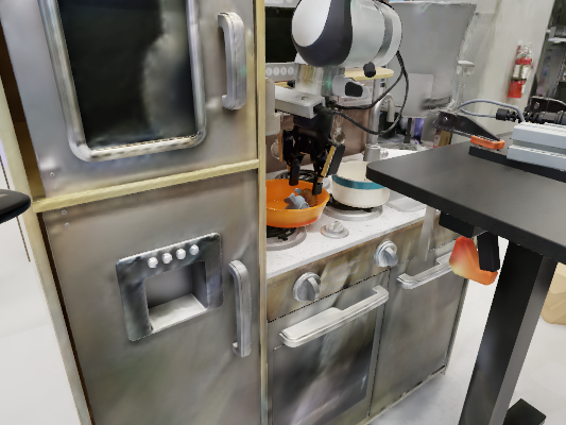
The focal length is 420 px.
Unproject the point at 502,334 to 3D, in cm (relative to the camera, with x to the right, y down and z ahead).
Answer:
(37.5, 20.7, 69.8)

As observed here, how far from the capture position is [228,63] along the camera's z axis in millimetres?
466

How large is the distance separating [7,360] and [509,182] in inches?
54.77

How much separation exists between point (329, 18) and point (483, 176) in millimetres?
273

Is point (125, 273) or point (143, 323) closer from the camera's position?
point (125, 273)

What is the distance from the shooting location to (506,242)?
1.913m

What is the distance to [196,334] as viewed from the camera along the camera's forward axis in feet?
2.011

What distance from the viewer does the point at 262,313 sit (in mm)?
667

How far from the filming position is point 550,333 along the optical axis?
1.353 m

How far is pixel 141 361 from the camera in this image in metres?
0.574

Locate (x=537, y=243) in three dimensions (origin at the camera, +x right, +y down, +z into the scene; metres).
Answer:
(0.217, 0.027, 0.348)

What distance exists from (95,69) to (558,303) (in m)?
1.516

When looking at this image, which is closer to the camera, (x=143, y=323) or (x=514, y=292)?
(x=143, y=323)

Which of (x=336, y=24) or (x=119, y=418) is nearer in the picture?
(x=336, y=24)

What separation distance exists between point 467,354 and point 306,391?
689 mm

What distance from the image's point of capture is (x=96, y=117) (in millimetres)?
429

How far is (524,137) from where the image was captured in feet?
1.573
